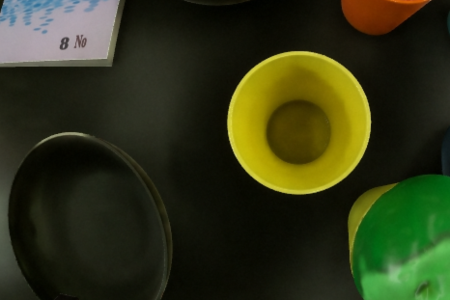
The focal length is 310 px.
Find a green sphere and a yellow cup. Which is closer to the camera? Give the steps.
Green sphere: at (417, 282), depth ≈ 10.2 cm
Yellow cup: at (287, 130), depth ≈ 24.3 cm
Compare the depths: 10.2 < 24.3
Answer: green sphere
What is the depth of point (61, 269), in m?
0.24
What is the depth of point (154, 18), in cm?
28.5
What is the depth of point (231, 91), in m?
0.26
